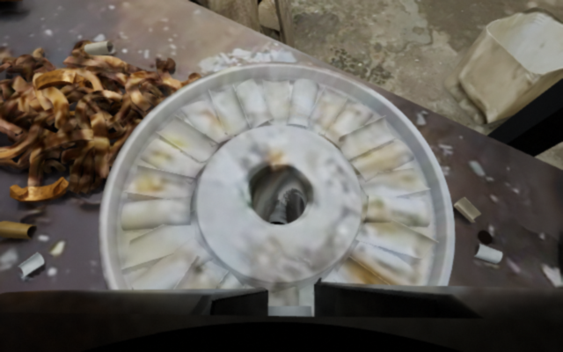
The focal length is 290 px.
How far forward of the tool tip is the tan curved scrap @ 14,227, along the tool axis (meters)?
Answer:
approx. 0.088 m
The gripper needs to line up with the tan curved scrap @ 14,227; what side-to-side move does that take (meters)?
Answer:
left 0.168 m
